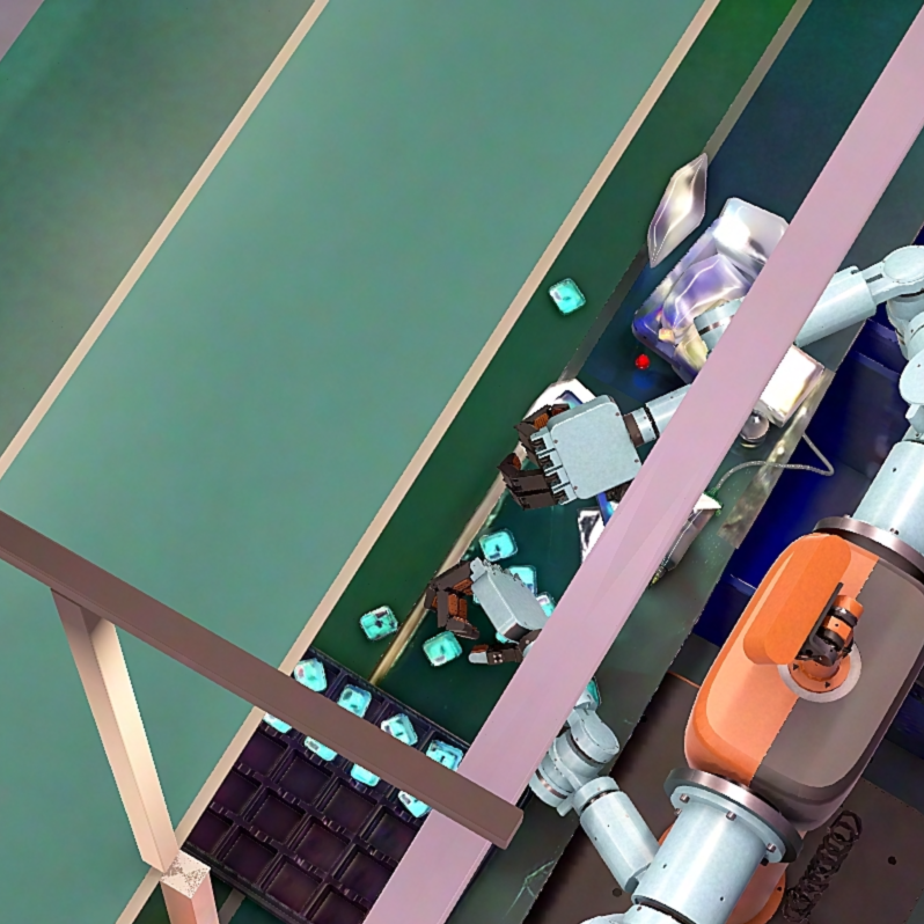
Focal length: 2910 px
1. From where this photo was taken, how far away is the shiny bag @ 677,225, in feet? A rough figure will do. Just the number.
13
2. Does the shiny bag @ 677,225 have a width larger than 0.14 ft?
Yes
